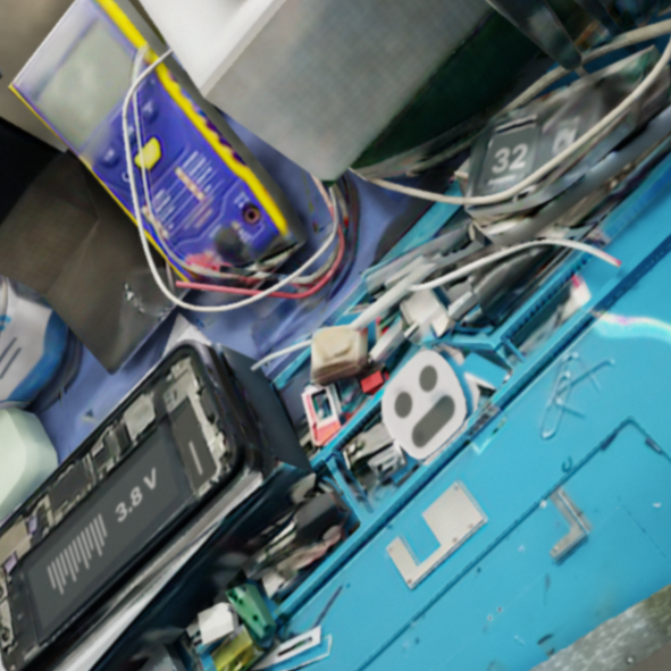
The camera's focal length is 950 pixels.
### For this image, determine the depth of the point at 48,349.
(A) 52.8 cm
(B) 233.6 cm
(C) 86.6 cm
(D) 142.3 cm
A

### Give me the depth of the point at 551,41.
(A) 8.9 cm
(B) 17.1 cm
(C) 4.6 cm
(D) 32.8 cm
D

### From where the camera sits, does the opened black phone near 30,581 lie nearer than the point at 434,504?
(A) No
(B) Yes
A

